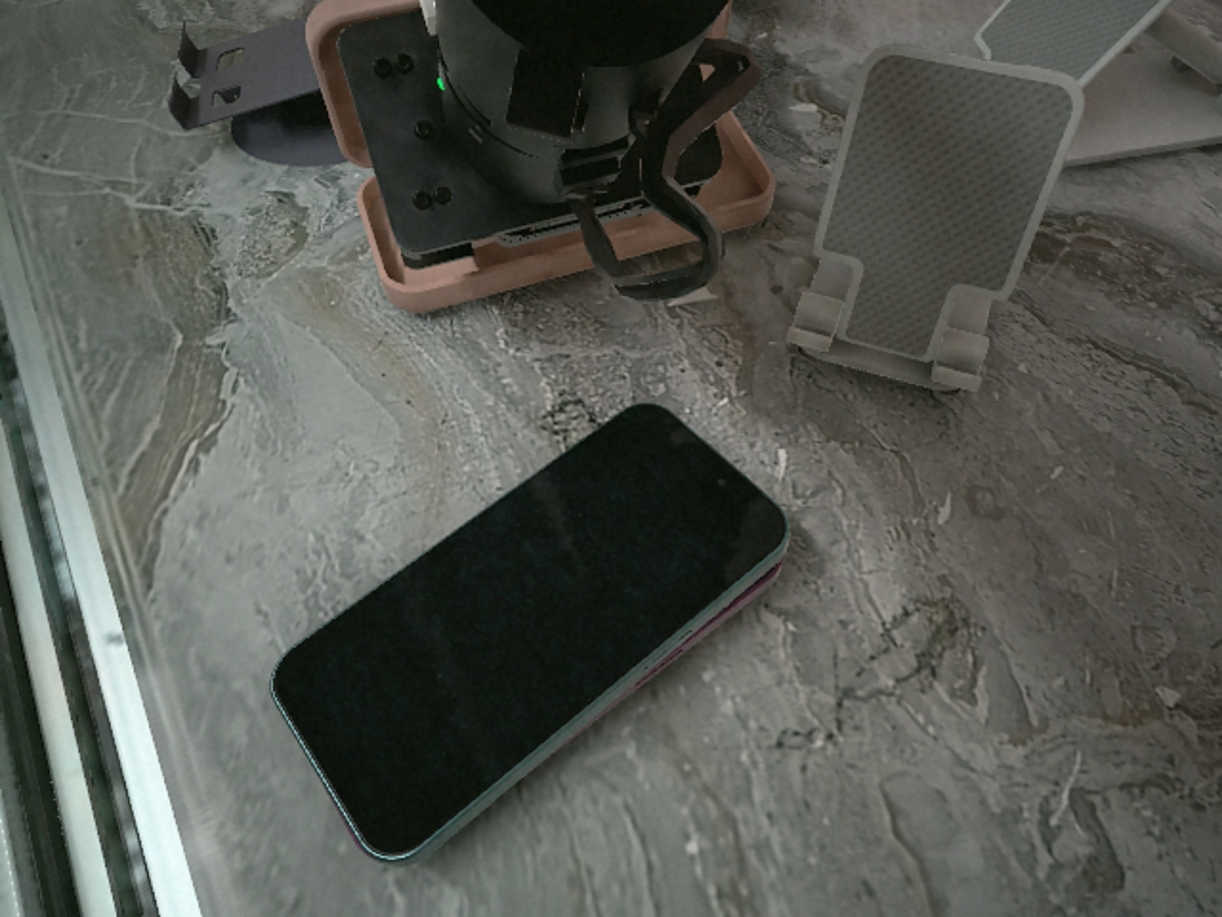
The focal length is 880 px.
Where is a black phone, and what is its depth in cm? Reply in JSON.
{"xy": [562, 623], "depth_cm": 24.7}
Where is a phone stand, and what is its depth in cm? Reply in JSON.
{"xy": [917, 209], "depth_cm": 28.2}
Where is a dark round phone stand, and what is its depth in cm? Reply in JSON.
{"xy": [279, 109], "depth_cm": 41.9}
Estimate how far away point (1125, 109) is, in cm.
38.5
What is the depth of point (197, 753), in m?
0.252
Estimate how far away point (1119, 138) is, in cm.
37.4
